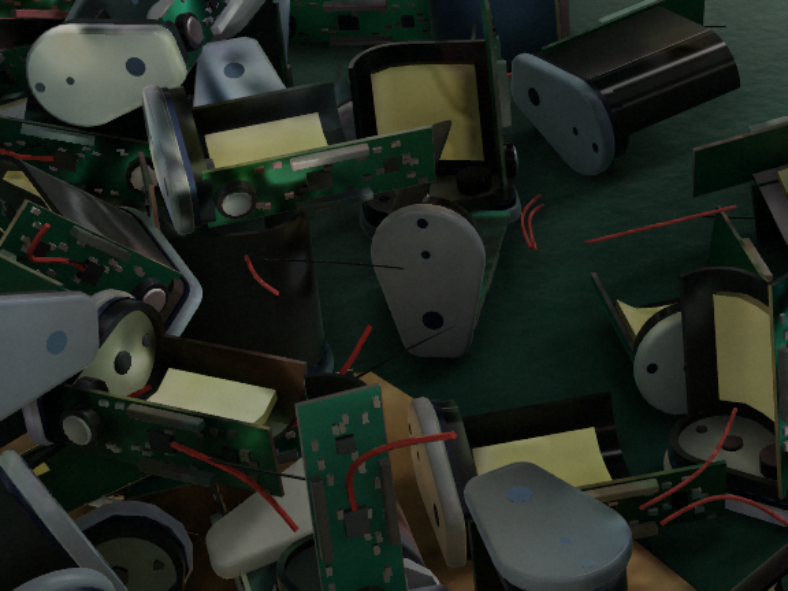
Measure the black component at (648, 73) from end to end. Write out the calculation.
Physical size ≈ 4.7 cm
Edges: (534, 124), (723, 41)
Size in the image = √((723 - 534)² + (124 - 41)²) = 206 px
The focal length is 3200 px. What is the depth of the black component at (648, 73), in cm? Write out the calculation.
Depth = focal length · physical size / size in the image = 3200 · 4.7 / 206 = 73.0 cm
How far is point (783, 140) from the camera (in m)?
0.693
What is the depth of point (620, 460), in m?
0.625
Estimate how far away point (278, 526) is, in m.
0.586
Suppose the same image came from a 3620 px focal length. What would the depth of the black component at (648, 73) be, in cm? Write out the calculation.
Depth = focal length · physical size / size in the image = 3620 · 4.7 / 206 = 82.6 cm
